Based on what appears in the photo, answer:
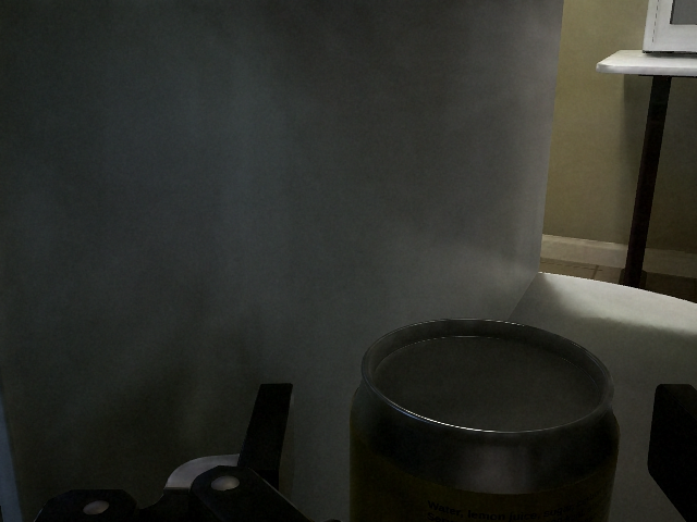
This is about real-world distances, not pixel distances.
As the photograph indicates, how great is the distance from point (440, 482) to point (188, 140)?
0.091 m

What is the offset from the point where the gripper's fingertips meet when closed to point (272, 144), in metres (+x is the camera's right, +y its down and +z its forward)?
(-0.047, -0.065, 0.028)

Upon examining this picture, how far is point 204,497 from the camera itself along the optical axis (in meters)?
0.107

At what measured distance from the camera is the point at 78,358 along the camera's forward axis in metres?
0.141

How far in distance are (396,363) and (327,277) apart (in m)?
0.080

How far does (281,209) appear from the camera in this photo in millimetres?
206

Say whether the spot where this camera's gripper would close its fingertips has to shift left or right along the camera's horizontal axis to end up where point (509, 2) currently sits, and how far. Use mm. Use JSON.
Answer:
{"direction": "right", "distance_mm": 64}

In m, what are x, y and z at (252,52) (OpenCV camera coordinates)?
(-0.024, -0.052, 0.181)

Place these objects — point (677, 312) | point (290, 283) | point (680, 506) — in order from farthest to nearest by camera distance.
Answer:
point (677, 312) → point (290, 283) → point (680, 506)

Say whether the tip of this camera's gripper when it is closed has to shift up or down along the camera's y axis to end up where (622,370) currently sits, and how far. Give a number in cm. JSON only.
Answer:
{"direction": "down", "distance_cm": 3.6}

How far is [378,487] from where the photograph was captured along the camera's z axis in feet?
0.473

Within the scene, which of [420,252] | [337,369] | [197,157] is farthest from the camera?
[420,252]

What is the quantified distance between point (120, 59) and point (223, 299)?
0.221 feet

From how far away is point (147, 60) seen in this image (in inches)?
5.78

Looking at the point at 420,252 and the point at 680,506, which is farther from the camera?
the point at 420,252

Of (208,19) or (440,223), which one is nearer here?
(208,19)

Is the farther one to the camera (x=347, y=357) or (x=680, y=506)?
(x=347, y=357)

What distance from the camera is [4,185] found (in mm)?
120

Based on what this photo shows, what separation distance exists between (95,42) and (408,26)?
0.545 feet

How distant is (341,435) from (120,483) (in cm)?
12.4

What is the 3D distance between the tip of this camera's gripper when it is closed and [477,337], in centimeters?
1.8

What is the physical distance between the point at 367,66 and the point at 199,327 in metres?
0.116

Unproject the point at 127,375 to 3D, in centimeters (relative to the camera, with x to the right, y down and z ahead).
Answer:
(-4.7, 2.4, 15.5)

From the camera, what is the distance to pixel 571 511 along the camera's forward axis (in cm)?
13.6

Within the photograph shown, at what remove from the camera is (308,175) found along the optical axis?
0.218 metres

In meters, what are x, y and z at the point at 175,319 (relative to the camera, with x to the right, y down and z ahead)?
(-0.040, 0.013, 0.168)

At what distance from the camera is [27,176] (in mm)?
124
